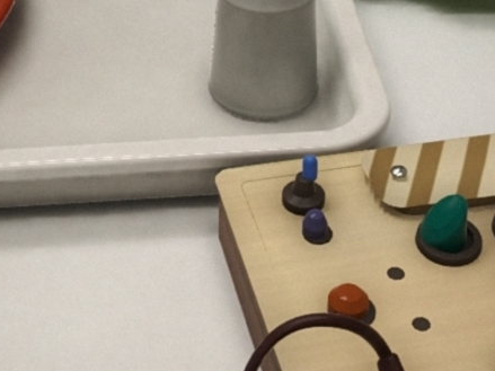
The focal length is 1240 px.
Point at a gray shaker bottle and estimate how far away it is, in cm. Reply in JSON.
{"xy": [270, 68], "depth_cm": 49.5}
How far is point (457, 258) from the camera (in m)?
0.406
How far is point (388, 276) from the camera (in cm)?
40.2
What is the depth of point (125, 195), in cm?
46.9
